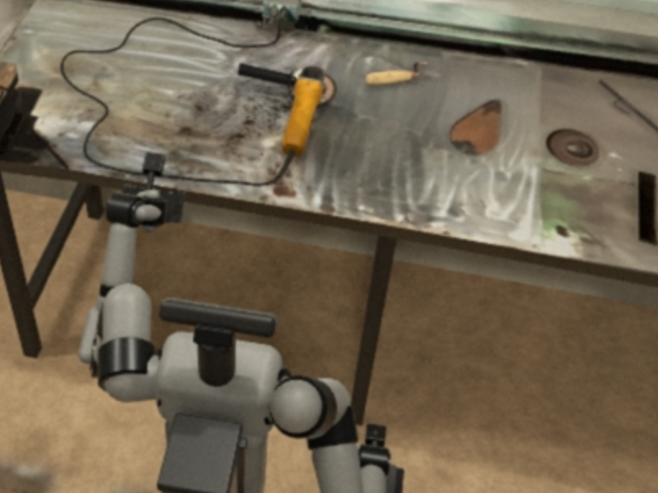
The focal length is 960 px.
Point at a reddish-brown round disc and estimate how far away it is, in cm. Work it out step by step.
Pixel: (581, 144)
Opposite edges: (547, 147), (599, 147)
Size in pixels = 599 - 547 = 52 px
Actual size: about 13.0 cm
Distance = focal length * actual size / size in pixels = 960 * 13.0 / 52 = 240.0 cm
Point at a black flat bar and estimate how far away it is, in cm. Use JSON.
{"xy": [652, 225], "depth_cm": 221.1}
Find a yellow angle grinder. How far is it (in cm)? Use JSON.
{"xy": [308, 82], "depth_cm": 241.5}
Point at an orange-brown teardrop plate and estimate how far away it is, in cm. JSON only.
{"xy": [468, 136], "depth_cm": 241.3}
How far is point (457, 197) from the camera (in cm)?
226.9
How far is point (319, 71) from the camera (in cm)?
245.6
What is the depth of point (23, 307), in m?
2.845
